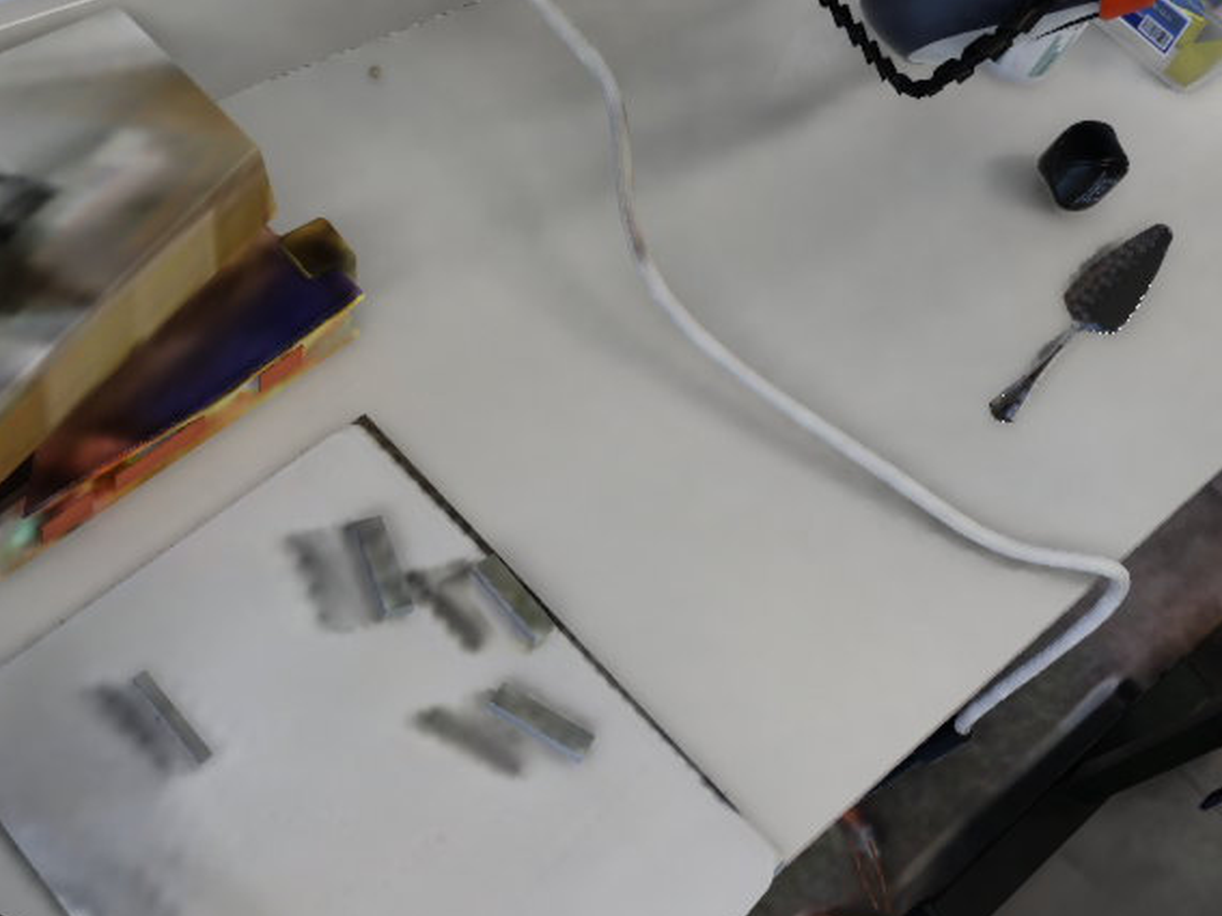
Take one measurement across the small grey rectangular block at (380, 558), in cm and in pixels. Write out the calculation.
Actual size: about 5.7 cm
Endpoints: (366, 519), (400, 616)
Size in the image = sqrt((400 - 366)^2 + (616 - 519)^2) = 103 px
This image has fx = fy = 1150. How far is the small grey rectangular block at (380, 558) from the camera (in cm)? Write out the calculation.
Distance from the camera = focal length * actual size / size in the image = 1150 * 5.7 / 103 = 63.6 cm
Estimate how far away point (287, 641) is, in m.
0.593
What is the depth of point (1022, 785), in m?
1.582
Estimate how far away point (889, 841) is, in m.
1.510
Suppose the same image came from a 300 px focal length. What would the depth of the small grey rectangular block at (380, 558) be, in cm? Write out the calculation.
Distance from the camera = focal length * actual size / size in the image = 300 * 5.7 / 103 = 16.6 cm
